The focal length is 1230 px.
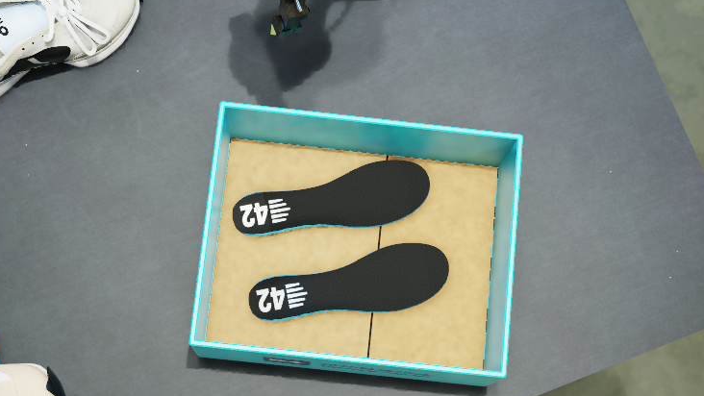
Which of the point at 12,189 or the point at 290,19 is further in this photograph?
the point at 12,189

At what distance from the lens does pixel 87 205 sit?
1596 mm

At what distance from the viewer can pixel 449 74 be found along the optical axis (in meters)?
1.661

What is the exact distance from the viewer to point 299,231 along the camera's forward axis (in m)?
1.595

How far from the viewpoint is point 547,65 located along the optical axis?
1.671m

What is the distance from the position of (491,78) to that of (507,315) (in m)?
0.370

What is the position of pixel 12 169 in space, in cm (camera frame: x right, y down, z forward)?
(-44.1, -3.7, 160.1)

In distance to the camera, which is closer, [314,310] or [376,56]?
[314,310]

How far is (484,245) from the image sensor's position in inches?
63.12

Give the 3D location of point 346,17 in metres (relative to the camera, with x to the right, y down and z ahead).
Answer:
(-0.007, -0.245, 1.671)

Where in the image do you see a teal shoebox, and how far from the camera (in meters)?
(482, 174), 1.624 meters

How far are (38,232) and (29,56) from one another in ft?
0.739

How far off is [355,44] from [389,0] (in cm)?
8.0

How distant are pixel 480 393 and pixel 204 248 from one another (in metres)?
0.406

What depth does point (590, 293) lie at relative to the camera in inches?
63.18

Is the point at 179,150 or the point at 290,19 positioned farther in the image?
the point at 179,150

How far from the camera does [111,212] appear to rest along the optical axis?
1.595m

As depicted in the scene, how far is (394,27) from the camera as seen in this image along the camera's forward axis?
5.486 feet
